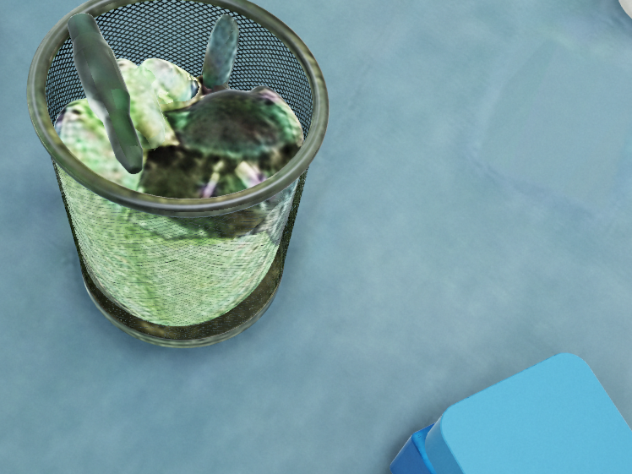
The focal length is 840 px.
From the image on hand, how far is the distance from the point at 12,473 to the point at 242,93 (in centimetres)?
15.2

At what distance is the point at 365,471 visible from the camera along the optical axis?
309mm

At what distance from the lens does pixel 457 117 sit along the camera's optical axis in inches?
16.02

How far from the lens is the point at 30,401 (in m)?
0.307

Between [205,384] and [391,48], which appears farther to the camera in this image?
[391,48]

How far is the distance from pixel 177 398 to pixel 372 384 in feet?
0.245

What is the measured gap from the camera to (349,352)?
33.4 centimetres

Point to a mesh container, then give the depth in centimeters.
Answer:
(313, 71), 27.5 centimeters

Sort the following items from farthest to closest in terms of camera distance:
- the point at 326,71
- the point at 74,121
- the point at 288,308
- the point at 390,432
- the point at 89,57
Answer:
1. the point at 326,71
2. the point at 288,308
3. the point at 390,432
4. the point at 74,121
5. the point at 89,57

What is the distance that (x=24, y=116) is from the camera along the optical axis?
0.372 meters

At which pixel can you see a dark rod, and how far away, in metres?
[115, 105], 0.252 metres

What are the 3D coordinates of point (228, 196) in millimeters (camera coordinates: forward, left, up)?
(246, 25, 11)

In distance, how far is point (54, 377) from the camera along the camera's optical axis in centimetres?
31.3

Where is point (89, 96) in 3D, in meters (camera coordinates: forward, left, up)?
(0.254, 0.065, 0.040)

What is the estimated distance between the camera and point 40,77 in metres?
0.259

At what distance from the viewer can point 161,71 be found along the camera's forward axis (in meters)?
0.285

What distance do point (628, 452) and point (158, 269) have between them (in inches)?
6.45

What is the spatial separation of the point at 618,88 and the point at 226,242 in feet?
0.862

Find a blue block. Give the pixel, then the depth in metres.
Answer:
[519, 463], 0.256 metres

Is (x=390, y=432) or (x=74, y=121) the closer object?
(x=74, y=121)
